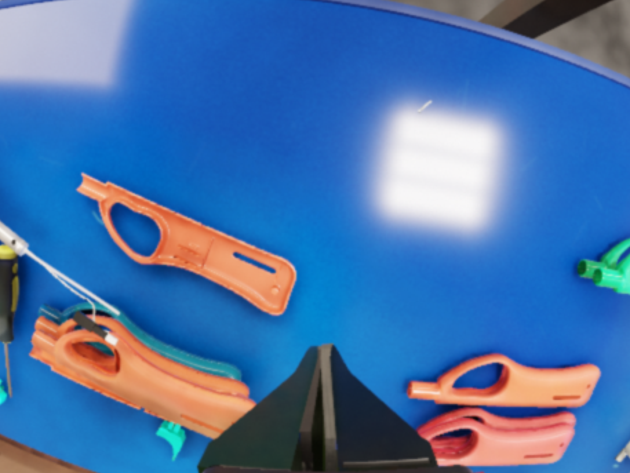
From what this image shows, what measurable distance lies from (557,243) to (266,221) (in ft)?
0.62

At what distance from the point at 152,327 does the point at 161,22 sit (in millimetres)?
196

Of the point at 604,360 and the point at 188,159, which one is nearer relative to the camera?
the point at 188,159

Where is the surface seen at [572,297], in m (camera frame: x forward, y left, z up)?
(0.245, -0.181, -0.042)

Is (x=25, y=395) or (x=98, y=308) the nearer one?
(x=98, y=308)

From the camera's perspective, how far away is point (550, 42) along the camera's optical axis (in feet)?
2.90

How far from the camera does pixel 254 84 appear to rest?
0.22 metres

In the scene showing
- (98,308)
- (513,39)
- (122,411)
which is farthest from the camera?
(122,411)

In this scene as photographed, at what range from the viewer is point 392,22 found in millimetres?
214

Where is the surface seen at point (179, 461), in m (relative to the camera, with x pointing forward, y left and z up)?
(0.277, 0.108, -0.177)

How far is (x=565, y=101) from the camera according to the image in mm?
219

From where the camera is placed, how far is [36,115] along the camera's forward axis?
227mm

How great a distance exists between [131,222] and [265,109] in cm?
10.9

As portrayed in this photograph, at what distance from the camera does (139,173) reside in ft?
0.77

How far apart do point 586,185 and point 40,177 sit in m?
0.37

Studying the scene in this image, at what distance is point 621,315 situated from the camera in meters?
0.25

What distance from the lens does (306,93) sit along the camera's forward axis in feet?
0.73
